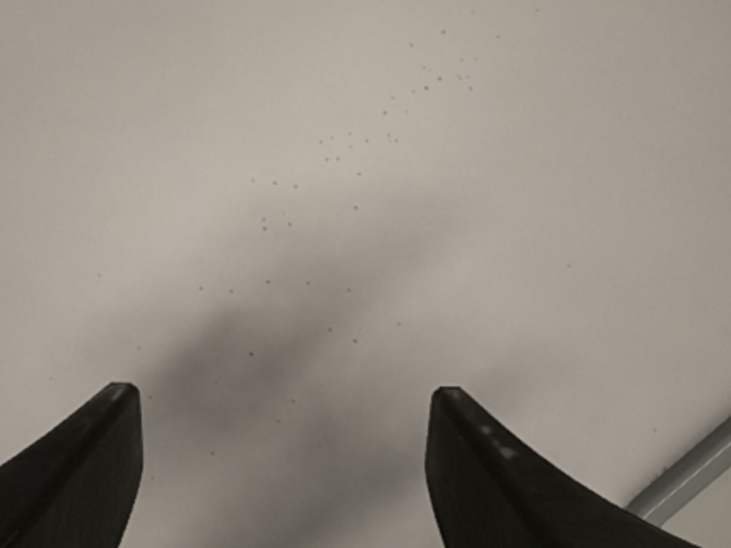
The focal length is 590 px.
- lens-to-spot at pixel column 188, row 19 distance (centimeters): 23.6
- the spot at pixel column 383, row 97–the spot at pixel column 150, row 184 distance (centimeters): 10.6
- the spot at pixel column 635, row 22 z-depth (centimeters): 26.2
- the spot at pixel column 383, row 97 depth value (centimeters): 25.0
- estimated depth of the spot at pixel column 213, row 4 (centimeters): 23.6
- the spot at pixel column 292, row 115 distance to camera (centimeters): 24.6
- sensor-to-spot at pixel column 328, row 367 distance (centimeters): 25.9
